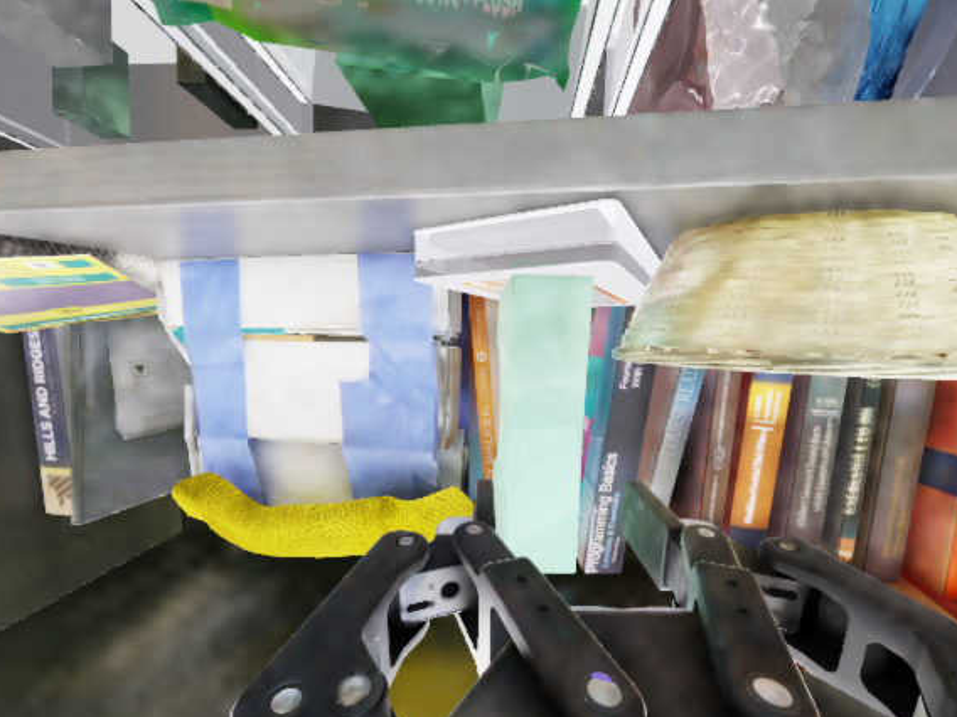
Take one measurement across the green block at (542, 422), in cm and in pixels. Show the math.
Physical size ≈ 4.2 cm
Endpoints: (498, 420), (582, 425)
Apparent size = √((582 − 498)² + (425 − 420)²) = 84 px
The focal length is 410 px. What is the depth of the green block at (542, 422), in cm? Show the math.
Distance from the camera = focal length × physical size ÷ apparent size = 410 × 4.2 ÷ 84 = 20.5 cm
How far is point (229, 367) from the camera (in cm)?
28.8
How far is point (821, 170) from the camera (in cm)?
14.2
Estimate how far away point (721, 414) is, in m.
0.329
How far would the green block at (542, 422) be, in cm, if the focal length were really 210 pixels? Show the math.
Distance from the camera = focal length × physical size ÷ apparent size = 210 × 4.2 ÷ 84 = 10.5 cm
